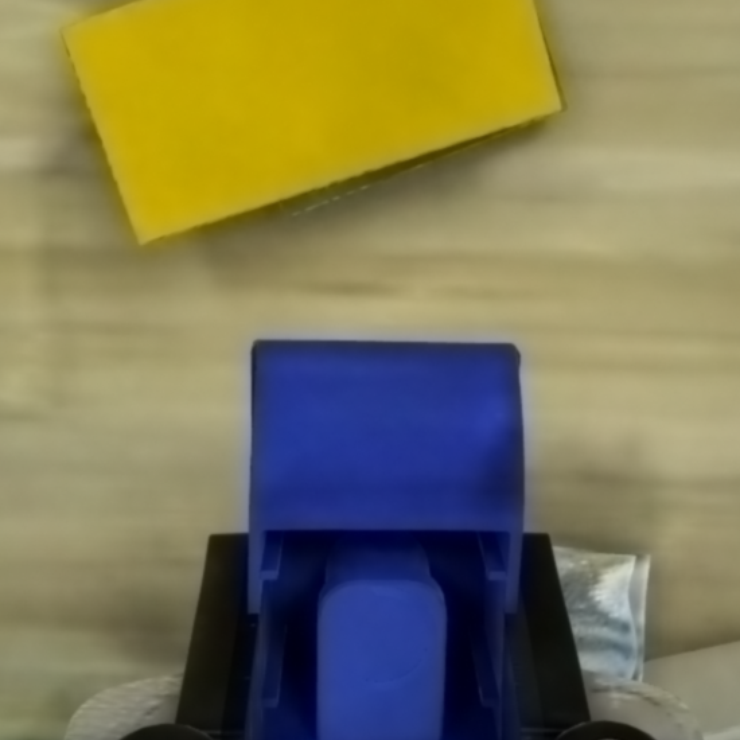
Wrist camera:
Query: What's the camera's distance to the yellow toy brick at pixel (273,67)? In centimetres, please. Answer in a sentence.
Result: It's 17.5 centimetres away.
Query: What's the camera's distance to the dark blue curved brick at pixel (377,568)? In centimetres, please. Answer in a sentence.
Result: It's 14.4 centimetres away.
Query: What's the camera's distance to pixel (331,32)? In centimetres, please. Answer in a sentence.
Result: It's 17.3 centimetres away.
Query: What's the camera's distance to pixel (318,210)? In centimetres, please. Answer in a sentence.
Result: It's 20.9 centimetres away.
Query: What's the camera's distance to pixel (498,98)? In centimetres, please. Answer in a sentence.
Result: It's 17.5 centimetres away.
Query: What's the camera's distance to pixel (244,291)? In centimetres, please. Answer in a sentence.
Result: It's 21.2 centimetres away.
